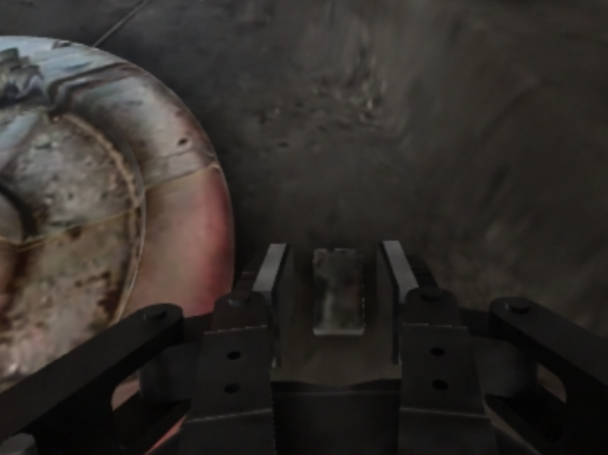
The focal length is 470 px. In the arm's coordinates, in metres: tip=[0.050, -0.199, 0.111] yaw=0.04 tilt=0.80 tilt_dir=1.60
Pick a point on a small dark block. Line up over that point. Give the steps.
Small dark block: pixel (346, 285)
Going straight down, the gripper lands at: (335, 290)
Error right in the picture ≈ 0.004 m
Error up in the picture ≈ 0.001 m
Picture right, in the arm's axes = (cos(yaw), sin(yaw)) = (cos(0.04), sin(0.04)) = (0.999, 0.040)
Picture up, in the arm's axes = (-sin(yaw), cos(yaw)) = (-0.040, 0.999)
Move = error right · picture right + error up · picture up = 0.004 · (0.999, 0.040) + 0.001 · (-0.040, 0.999) = (0.004, 0.001) m
New position = tip + move = (0.050, -0.199) + (0.004, 0.001) = (0.054, -0.198) m
Distance to move = √(0.004² + 0.001²) = 0.004 m
Lined up before the move (within 0.02 m)? 0.004 < 0.02, so yes
